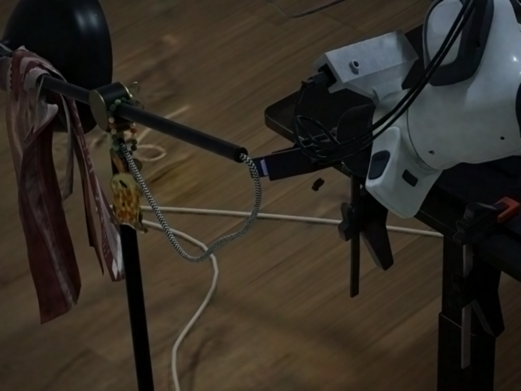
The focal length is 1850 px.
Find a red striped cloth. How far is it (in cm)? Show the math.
Position in the image: (40, 191)
Endpoints: (27, 50), (73, 308)
Apparent span = √((73 - 27)² + (308 - 50)²) = 262 px
Real span ≈ 34.0 cm
Depth = focal length · real span / apparent span = 1850 · 34.0 / 262 = 240.1 cm
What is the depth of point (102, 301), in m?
3.634
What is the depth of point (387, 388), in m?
3.396
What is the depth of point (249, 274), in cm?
367.9
